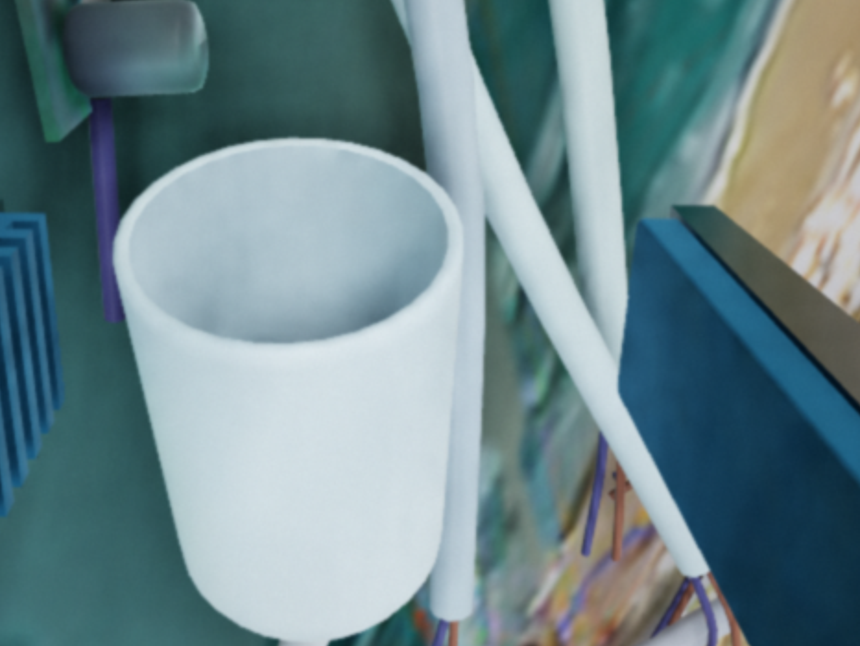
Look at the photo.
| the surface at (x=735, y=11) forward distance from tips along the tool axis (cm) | 4.7 |
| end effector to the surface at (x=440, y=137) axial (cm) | 1.6 |
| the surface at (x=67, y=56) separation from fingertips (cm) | 2.9 |
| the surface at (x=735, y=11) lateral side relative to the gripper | right |
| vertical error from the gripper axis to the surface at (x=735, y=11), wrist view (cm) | up by 1.7 |
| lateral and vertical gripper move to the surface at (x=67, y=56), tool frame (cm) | left by 2.1, up by 1.9 |
